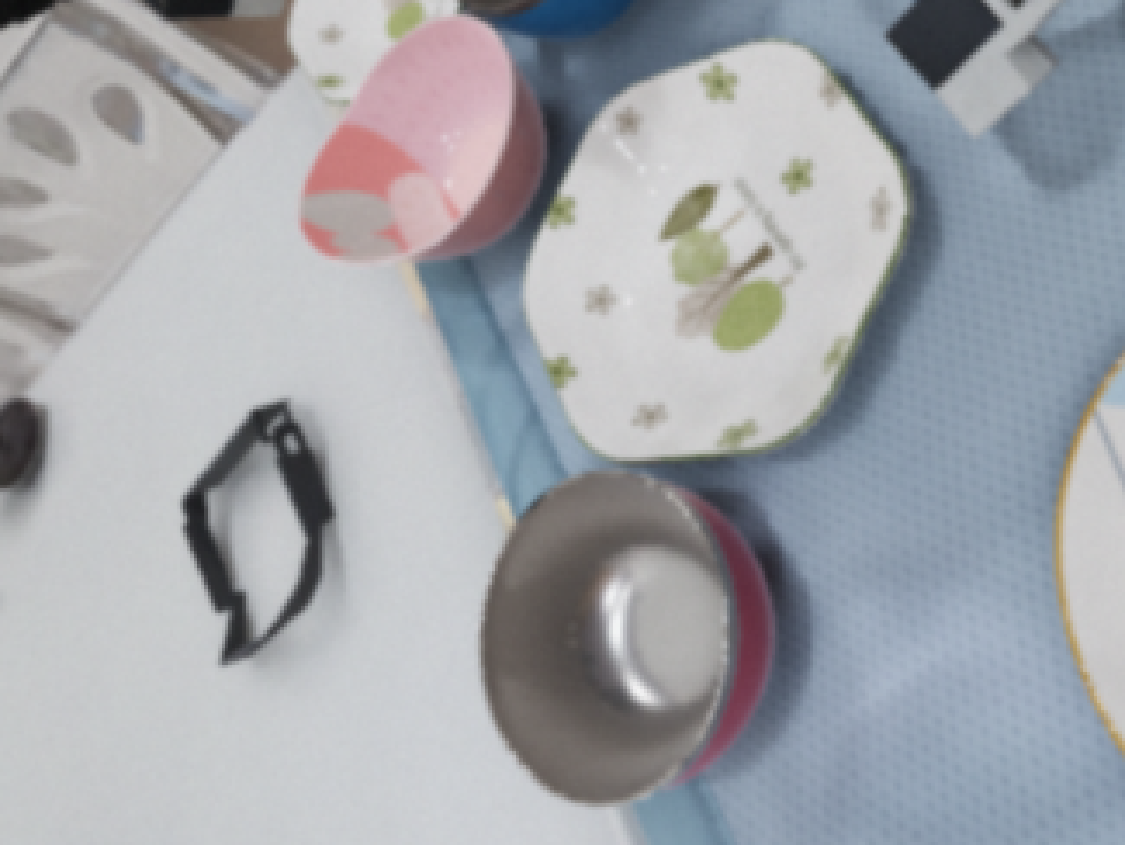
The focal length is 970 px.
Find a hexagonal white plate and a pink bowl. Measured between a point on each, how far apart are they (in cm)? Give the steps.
Hexagonal white plate: at (735, 313), depth ≈ 43.4 cm
Pink bowl: at (424, 102), depth ≈ 55.5 cm
Offset in the image plane ≈ 21.1 cm
Depth offset = 55.5 - 43.4 = 12.1 cm
Straight-line distance = sqrt(offset in the image plane^2 + depth offset^2) = sqrt(21.1^2 + 12.1^2) = 24.3 cm
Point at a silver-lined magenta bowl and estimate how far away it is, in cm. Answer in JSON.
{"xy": [583, 659], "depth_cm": 41.5}
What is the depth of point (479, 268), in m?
0.545
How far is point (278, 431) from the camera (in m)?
0.585
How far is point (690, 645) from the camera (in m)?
0.401
